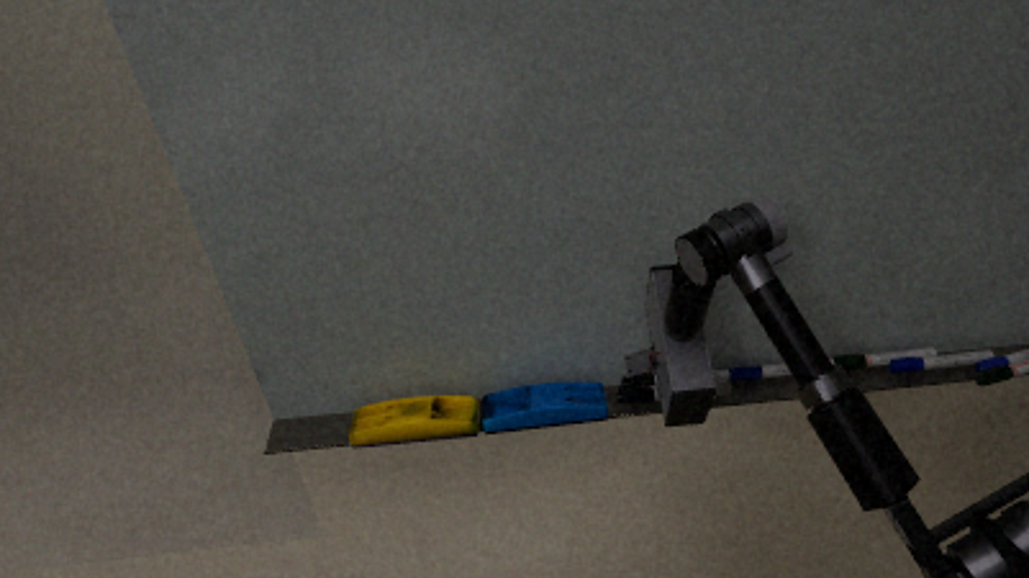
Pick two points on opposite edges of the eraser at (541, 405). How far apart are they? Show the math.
Actual size ≈ 14.9 cm
Opposite edges: (482, 412), (605, 398)
Apparent size = √((605 - 482)² + (412 - 398)²) = 124 px
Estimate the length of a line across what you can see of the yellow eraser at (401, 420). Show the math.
Actual size ≈ 15.2 cm
Opposite edges: (349, 426), (479, 413)
Apparent size = √((479 - 349)² + (426 - 413)²) = 131 px
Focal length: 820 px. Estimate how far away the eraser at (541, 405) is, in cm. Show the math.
Distance = focal length · actual size / apparent size = 820 · 14.9 / 124 = 98.5 cm
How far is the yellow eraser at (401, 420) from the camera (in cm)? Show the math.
Distance = focal length · actual size / apparent size = 820 · 15.2 / 131 = 95.1 cm
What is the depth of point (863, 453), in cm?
69.0
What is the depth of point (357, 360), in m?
0.966
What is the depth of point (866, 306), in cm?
101.7
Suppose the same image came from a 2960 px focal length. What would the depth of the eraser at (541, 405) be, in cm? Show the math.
Distance = focal length · actual size / apparent size = 2960 · 14.9 / 124 = 355.7 cm
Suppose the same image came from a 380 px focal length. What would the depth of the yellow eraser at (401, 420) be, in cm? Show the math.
Distance = focal length · actual size / apparent size = 380 · 15.2 / 131 = 44.1 cm
